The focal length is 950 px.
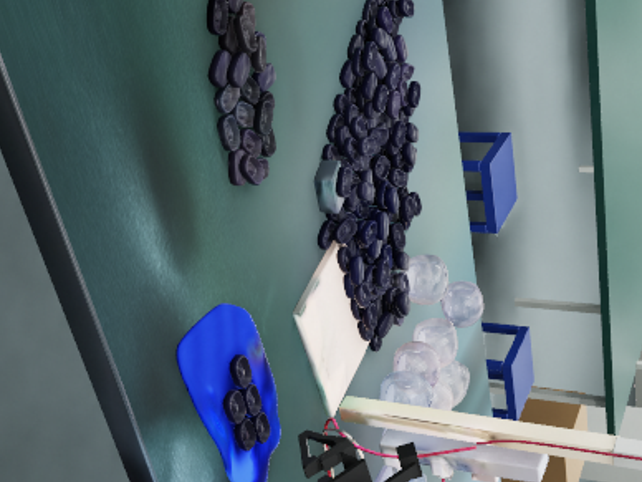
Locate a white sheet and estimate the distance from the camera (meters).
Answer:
(335, 366), 1.604 meters

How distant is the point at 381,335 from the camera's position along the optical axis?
5.717ft

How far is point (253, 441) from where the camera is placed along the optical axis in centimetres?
136.8

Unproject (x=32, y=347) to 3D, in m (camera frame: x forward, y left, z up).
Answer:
(2.063, 0.616, -0.226)

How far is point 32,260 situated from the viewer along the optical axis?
2047mm

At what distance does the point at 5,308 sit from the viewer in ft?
6.53

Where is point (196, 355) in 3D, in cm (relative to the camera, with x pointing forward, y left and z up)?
(125.0, 16.3, -14.9)

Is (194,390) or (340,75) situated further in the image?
(340,75)

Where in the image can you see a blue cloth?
[202, 347]

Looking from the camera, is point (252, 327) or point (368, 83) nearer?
point (252, 327)

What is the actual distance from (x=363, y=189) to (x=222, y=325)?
1.296 feet

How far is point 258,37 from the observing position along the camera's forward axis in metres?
1.30

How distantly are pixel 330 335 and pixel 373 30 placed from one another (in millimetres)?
526

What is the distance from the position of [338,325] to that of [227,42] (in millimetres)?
555

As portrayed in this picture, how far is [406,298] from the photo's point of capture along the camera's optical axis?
173.7 cm

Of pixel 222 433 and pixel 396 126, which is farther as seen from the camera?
pixel 396 126

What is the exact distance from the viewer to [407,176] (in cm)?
185.0

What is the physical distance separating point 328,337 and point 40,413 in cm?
83.9

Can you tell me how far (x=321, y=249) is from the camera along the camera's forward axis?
155.8 cm
